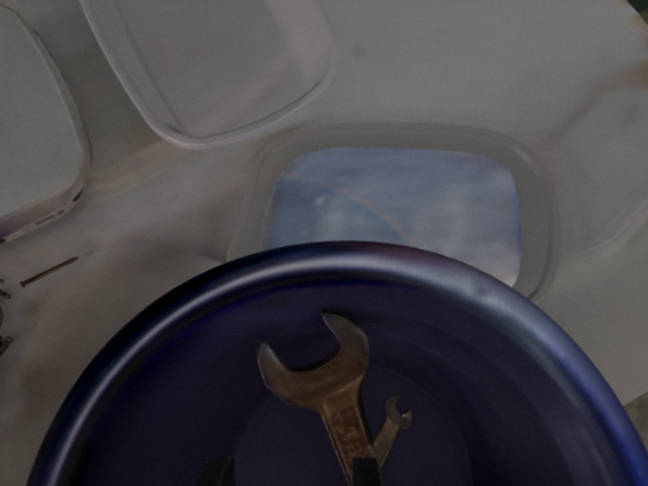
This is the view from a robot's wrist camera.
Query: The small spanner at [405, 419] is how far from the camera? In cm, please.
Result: 38.4 cm
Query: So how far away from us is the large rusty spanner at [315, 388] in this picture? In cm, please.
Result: 28.7 cm
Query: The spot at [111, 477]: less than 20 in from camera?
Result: yes
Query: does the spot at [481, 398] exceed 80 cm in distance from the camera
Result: no
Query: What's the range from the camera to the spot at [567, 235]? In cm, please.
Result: 42.6 cm
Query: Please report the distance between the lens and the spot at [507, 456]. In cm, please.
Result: 33.4 cm
